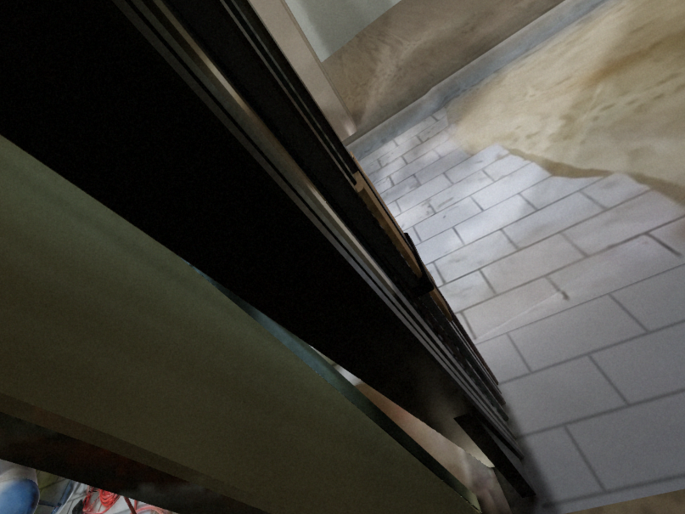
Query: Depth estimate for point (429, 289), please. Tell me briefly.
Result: Roughly 38.8 cm from the viewpoint.
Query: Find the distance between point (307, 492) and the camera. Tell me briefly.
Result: I'd estimate 23.7 cm.
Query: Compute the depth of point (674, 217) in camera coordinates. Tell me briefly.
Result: Looks like 85.9 cm.
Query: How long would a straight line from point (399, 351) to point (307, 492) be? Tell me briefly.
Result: About 12.4 cm, straight-line.
